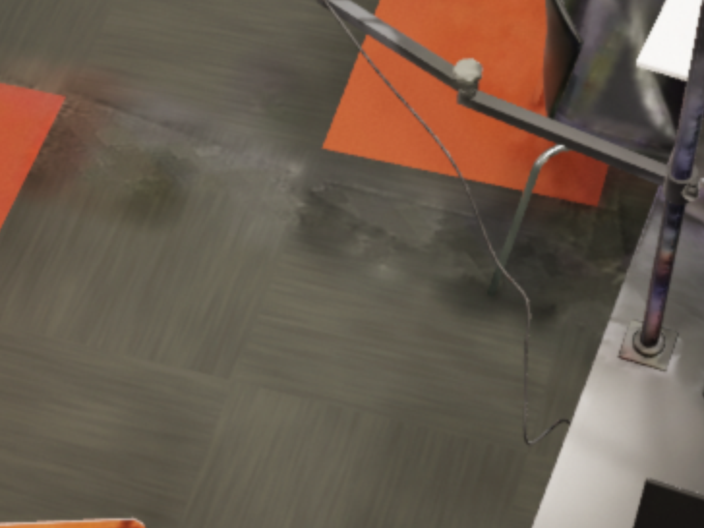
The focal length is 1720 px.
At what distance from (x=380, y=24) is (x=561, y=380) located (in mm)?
1282

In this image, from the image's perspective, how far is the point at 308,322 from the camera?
3.538 meters

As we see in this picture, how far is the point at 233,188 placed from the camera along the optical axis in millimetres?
3740

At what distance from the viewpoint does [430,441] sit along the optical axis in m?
3.370

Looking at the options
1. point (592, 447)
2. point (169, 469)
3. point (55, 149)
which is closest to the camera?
point (592, 447)

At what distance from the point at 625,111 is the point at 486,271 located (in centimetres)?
52.1

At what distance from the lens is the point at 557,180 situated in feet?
12.202

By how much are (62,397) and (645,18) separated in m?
1.373

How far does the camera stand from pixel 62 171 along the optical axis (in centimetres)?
378.5

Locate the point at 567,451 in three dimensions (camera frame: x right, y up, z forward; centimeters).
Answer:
(30.3, -26.4, 243.5)

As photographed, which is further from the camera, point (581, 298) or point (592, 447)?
point (581, 298)

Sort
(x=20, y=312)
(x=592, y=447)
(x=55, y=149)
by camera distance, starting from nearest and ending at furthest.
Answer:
1. (x=592, y=447)
2. (x=20, y=312)
3. (x=55, y=149)

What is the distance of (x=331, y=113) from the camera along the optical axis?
385.0 cm

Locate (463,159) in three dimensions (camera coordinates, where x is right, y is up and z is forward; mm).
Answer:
(241, 227, 3761)

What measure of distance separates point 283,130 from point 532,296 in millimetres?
694

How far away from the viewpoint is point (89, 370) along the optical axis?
3.489m

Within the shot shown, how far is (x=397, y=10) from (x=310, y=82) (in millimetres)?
290

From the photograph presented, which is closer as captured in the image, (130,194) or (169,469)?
(169,469)

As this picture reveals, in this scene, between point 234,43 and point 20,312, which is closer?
point 20,312

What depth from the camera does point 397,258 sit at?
3.620m

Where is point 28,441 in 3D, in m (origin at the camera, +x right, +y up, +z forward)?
(-0.645, -0.354, 3.399)

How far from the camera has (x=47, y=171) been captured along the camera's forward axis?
149.08 inches

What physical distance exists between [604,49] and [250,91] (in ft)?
2.988
